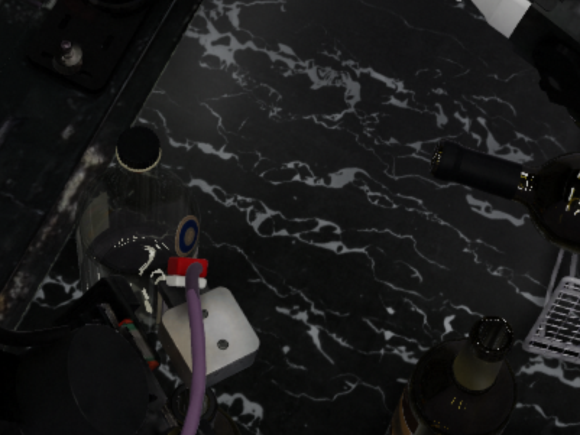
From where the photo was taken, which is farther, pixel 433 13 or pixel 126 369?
pixel 433 13

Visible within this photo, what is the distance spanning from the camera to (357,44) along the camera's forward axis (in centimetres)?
151.9

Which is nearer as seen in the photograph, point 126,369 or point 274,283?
point 126,369

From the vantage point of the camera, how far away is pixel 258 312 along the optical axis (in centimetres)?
141.3

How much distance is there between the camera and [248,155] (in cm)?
146.8

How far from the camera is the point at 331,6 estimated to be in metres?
1.532

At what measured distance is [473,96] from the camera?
59.35 inches

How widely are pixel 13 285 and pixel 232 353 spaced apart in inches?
21.00

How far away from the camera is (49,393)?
0.840 meters

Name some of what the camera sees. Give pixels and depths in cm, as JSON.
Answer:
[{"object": "dark wine bottle", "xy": [456, 403], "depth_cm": 117.5}]

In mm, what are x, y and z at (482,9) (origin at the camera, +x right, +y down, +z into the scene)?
(121, -131, 1110)

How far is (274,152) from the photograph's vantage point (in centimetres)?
147.1

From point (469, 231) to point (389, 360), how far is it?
0.436ft

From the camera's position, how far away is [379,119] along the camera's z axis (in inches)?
58.71

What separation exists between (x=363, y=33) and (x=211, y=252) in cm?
24.3

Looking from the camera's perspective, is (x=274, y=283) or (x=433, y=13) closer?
(x=274, y=283)

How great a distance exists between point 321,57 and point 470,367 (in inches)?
17.80

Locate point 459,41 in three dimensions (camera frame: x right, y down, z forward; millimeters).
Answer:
(147, -153, 1528)
